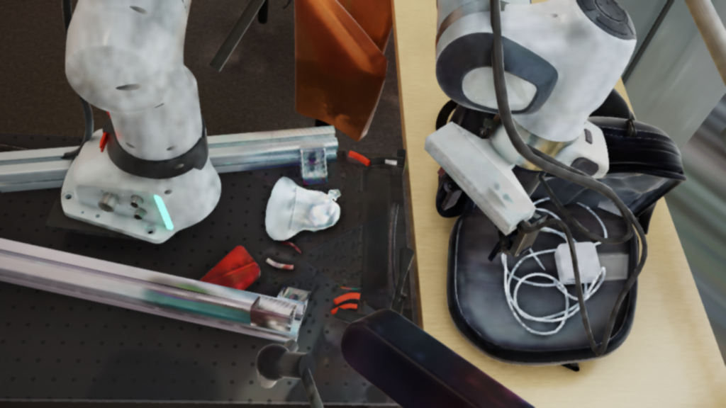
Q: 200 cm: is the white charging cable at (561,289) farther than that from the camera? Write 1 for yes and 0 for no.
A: 0
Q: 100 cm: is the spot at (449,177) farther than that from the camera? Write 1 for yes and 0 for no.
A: 0
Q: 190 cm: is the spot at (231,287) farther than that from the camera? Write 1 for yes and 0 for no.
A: 0
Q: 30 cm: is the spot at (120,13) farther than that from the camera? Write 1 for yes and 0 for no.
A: 1
